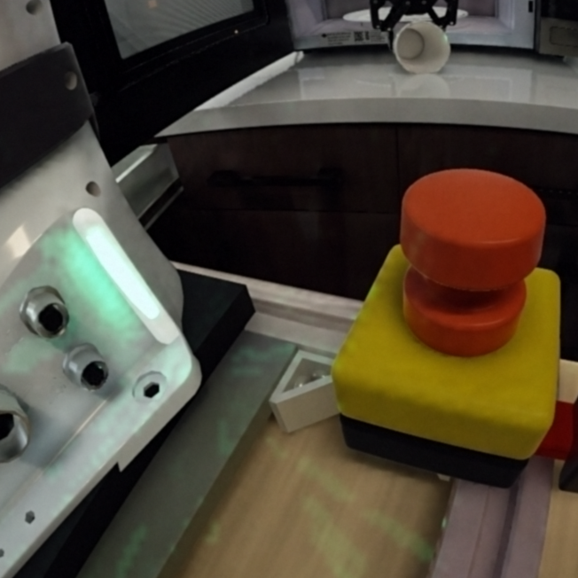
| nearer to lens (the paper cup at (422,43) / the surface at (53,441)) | The surface at (53,441) |
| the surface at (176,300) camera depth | 20 cm |
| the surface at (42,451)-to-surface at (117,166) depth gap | 78 cm |
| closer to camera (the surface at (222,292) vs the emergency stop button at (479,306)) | The emergency stop button at (479,306) |
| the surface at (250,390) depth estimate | 19 cm |
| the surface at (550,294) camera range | 12 cm |
